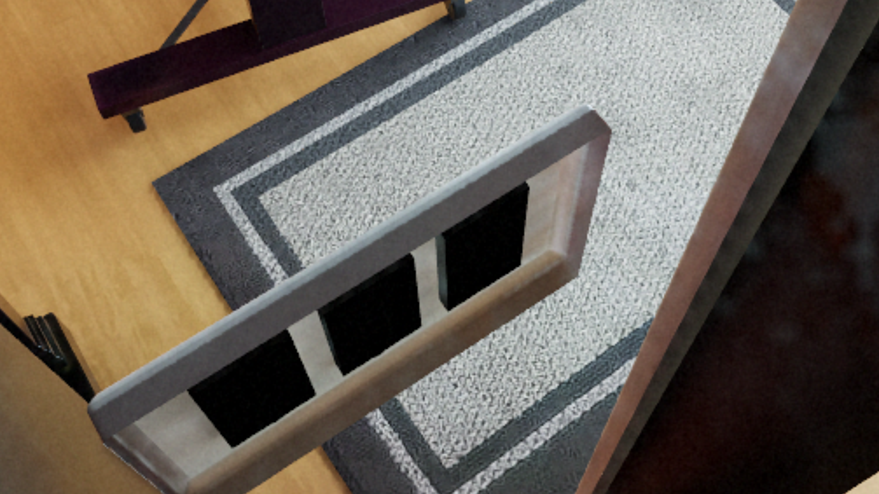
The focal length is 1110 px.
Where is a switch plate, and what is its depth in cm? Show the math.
Position in the image: (201, 439)
Endpoints: (133, 468), (599, 187)
Size in pixels = sqrt((599 - 133)**2 + (468 - 187)**2) = 544 px
Actual size ~ 18.3 cm
Depth = focal length * actual size / size in pixels = 1110 * 18.3 / 544 = 37.3 cm
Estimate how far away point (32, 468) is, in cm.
81.9
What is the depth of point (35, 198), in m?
1.691
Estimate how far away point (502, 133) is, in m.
1.739
